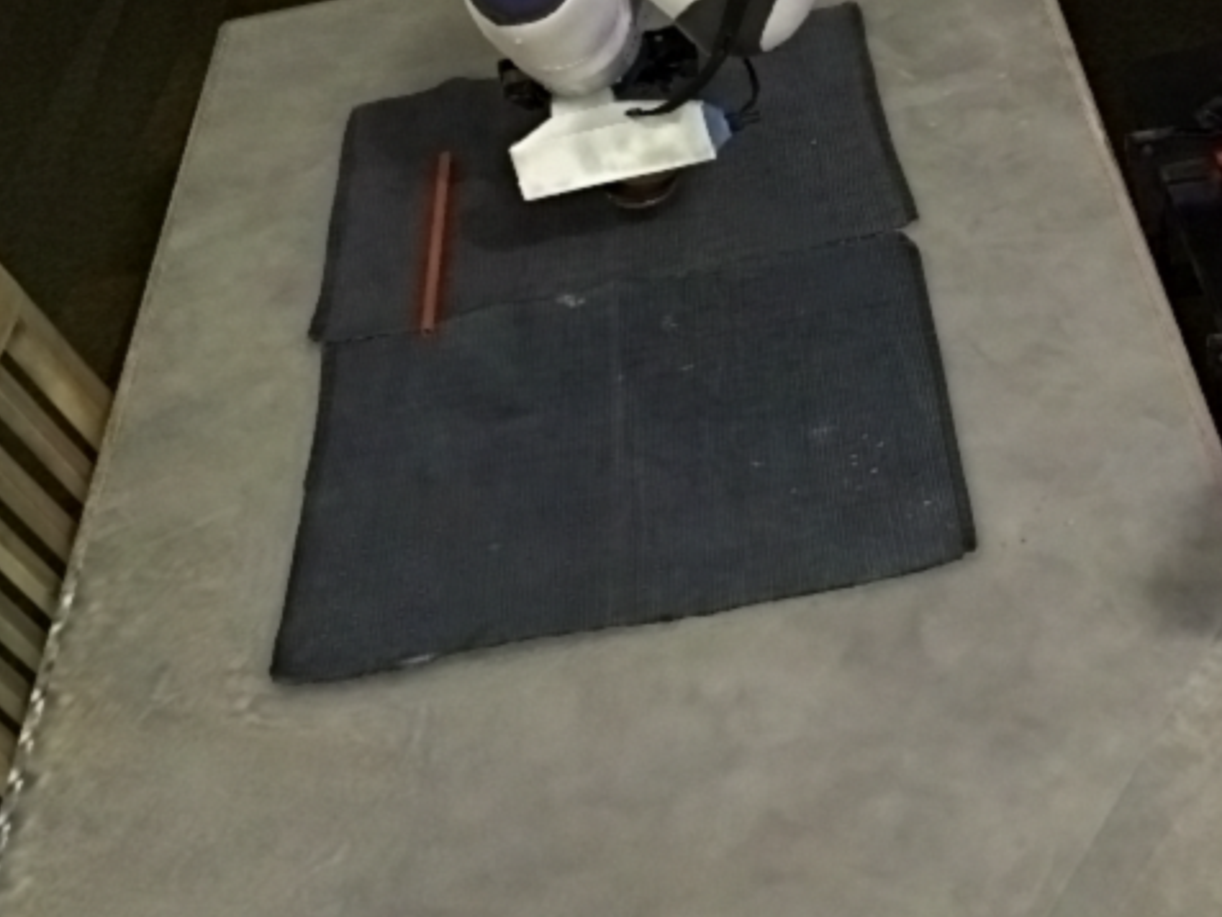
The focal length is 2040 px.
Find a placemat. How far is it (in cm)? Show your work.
Position in the image: (689, 484)
Opposite edges: (300, 512), (949, 396)
Size in the image = sqrt((949 - 300)^2 + (512 - 396)^2) = 659 px
Real size ≈ 43.5 cm
Depth = focal length * real size / size in the image = 2040 * 43.5 / 659 = 134.7 cm
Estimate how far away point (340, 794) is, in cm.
115.7
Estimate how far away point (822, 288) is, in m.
1.447
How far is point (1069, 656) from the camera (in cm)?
115.2
